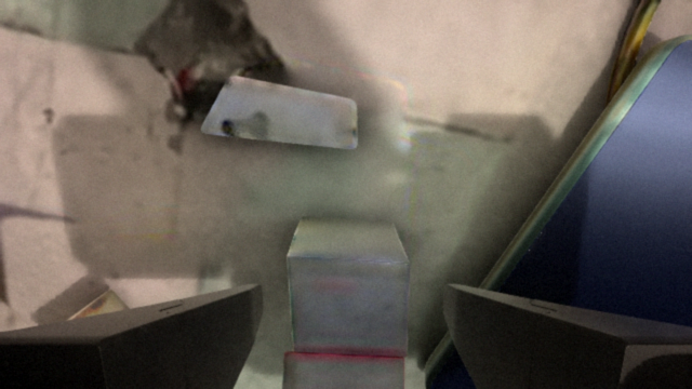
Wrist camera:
sideways move to the yellow extension cord seen at <641, 12> (centimeters): 10 to the right
finger-to-small white slab seen at <254, 97> gap (centimeters): 7
fingertips → the spot at <500, 277> (centimeters): 6
the yellow extension cord seen at <641, 12> camera depth (centimeters): 13
the spot at <626, 14> lateral side relative to the gripper: right
TCP to the spot at <626, 14> along tool axis (centimeters): 3
the spot at <608, 129> offset from fingertips (centimeters): 9 to the right, then 5 up, then 1 forward
